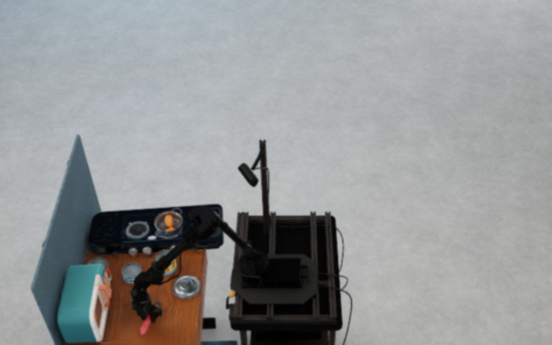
**Question:** Need the farther of the metal pot at pixel column 160, row 227 and point column 74, row 335 from the camera.
**Answer:** The metal pot at pixel column 160, row 227

**Question:** Q: distance between the metal pot at pixel column 160, row 227 and point column 278, row 266? No need to be exact. Spell it out.
**Answer:** Forty-six centimetres

**Question:** Tell me the distance from the viewpoint to point column 291, row 286. No need to be exact. Spell it out.
**Answer:** Two hundred fifteen centimetres

**Question:** What's the z-distance of point column 259, row 278 from the camera? No need to be exact. Spell it out.
**Answer:** Two hundred thirteen centimetres

